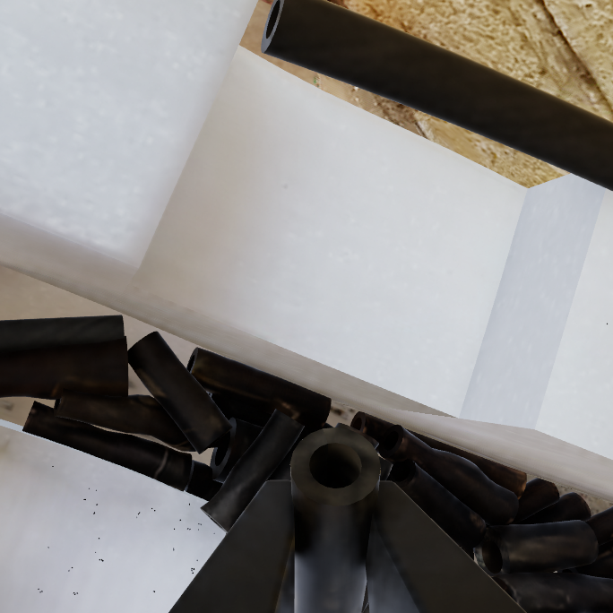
Prompt: The long black tube at (480, 100): still ahead of the fingertips after they advance 2 in in the direction they face? Reply YES or NO.
Response: NO

Prompt: For the long black tube at (480, 100), give the up-or-down offset from the gripper's boresight in the wrist image.
Response: Up by 2.2 in

Prompt: So is the long black tube at (480, 100) left of the fingers, or right of them?
Response: Right

